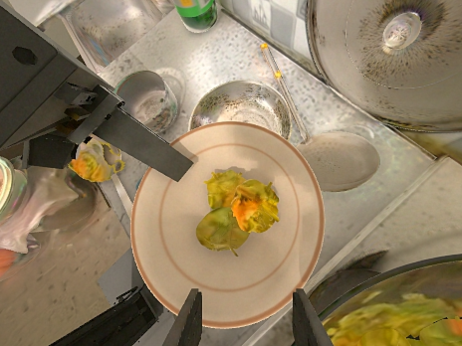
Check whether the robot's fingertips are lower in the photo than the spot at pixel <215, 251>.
yes

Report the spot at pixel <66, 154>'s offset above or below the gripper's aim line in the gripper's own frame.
3.5 inches up

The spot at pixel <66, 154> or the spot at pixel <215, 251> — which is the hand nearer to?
spot at pixel <215, 251>

